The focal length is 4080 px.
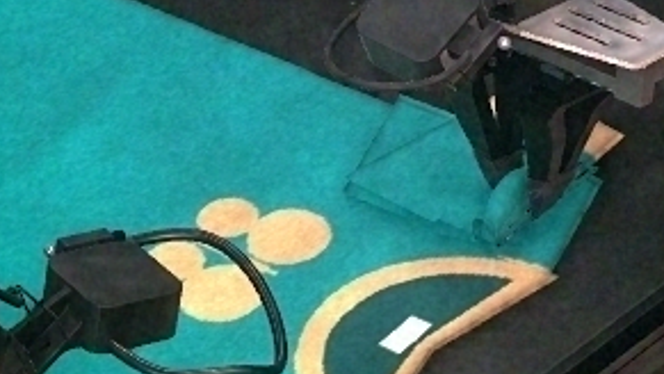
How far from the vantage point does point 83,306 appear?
1716 millimetres

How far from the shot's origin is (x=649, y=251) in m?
1.98

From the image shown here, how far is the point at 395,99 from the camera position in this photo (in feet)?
6.86

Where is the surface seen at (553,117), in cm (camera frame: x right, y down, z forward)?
(10.4, -3.3, 191.7)

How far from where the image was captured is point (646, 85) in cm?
188.9

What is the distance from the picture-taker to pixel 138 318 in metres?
1.72

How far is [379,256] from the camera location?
1.98 meters

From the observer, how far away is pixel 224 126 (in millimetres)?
2074

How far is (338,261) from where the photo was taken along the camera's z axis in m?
1.98

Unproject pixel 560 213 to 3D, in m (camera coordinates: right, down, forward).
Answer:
(0.112, 0.013, 1.998)

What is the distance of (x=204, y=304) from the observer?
1.97 meters

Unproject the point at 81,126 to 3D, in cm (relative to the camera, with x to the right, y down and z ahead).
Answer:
(-12.8, -3.1, 208.4)
